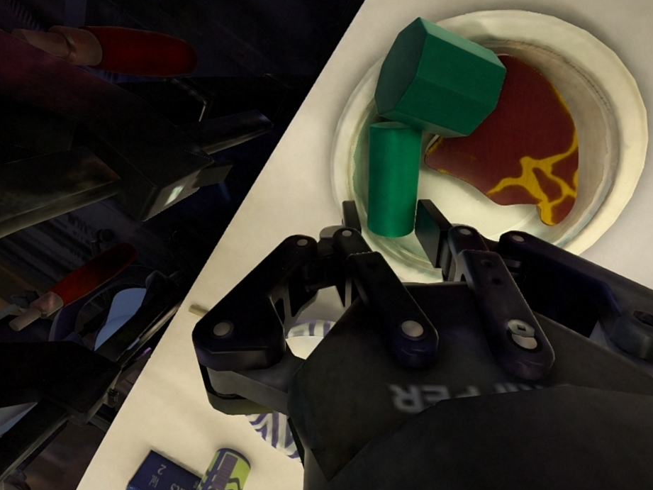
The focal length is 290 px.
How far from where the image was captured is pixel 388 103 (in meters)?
0.12

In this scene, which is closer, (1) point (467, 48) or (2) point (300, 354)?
(1) point (467, 48)

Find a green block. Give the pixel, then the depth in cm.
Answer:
(401, 162), 14.4 cm

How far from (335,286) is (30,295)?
1.52 m

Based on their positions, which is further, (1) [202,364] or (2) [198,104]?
(2) [198,104]

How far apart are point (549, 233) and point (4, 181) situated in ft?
0.76

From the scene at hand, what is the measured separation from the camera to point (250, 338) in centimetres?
7.7

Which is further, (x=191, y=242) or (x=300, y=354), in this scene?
(x=191, y=242)

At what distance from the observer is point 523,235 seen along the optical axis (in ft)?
0.39

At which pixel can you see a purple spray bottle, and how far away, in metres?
(232, 469), 0.395 metres

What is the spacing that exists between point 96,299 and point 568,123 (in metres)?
1.80

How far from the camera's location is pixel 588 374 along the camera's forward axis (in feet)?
0.23

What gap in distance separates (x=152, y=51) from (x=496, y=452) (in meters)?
0.22

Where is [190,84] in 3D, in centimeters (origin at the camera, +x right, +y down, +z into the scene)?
(-15.2, -18.1, 30.8)

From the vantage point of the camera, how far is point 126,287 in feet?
5.12

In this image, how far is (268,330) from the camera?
83mm

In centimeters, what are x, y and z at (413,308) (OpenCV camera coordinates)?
(2.2, 1.5, 7.7)

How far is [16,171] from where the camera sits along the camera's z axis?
8.2 centimetres

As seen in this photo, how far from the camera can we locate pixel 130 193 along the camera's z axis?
4.11 inches
